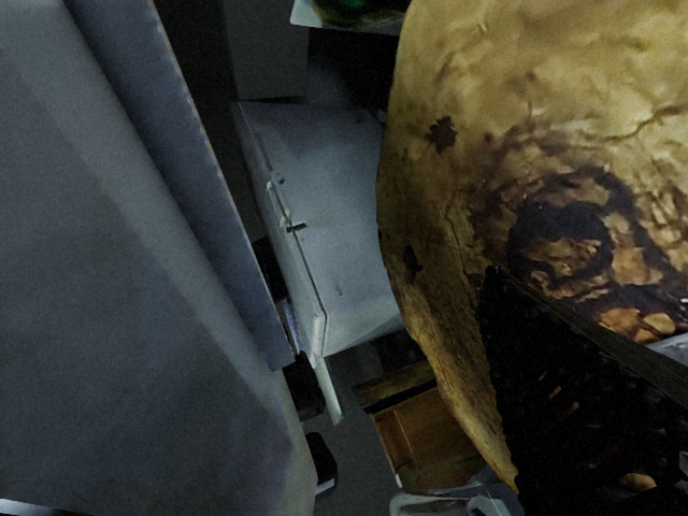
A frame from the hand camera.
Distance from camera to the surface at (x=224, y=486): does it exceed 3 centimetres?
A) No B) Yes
B)
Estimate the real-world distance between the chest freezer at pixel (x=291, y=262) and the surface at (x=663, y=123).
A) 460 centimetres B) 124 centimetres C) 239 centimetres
B)
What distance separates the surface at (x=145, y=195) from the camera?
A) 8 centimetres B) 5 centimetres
B)
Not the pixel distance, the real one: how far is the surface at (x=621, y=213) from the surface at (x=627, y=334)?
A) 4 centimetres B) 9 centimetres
B)
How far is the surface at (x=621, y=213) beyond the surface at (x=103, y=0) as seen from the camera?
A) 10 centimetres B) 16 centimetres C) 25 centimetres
B)
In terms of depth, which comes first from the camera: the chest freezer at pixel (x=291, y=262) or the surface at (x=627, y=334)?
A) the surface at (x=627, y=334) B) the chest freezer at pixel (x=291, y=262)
A)
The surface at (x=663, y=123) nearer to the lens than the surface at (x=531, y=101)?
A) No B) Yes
B)
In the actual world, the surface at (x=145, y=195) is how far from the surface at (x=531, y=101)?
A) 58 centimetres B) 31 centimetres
B)
